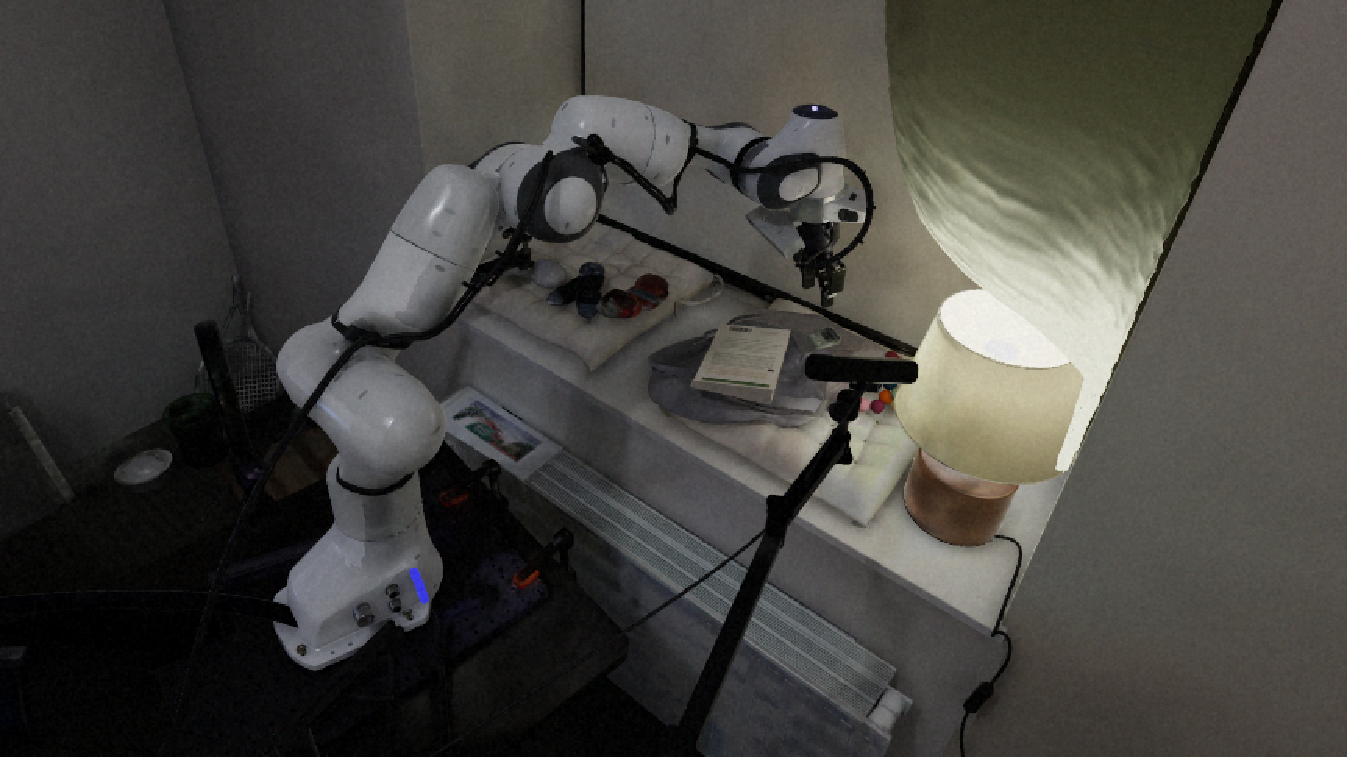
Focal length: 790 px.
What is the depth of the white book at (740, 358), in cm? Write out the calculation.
Physical size: about 13.6 cm
Endpoints: (708, 350), (780, 368)
Size in the image = sqrt((780 - 708)^2 + (368 - 350)^2) = 74 px
Distance from the camera = focal length * physical size / size in the image = 790 * 13.6 / 74 = 145.2 cm
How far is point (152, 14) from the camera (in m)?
2.030
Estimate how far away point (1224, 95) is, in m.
0.846
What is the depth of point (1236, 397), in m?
0.813
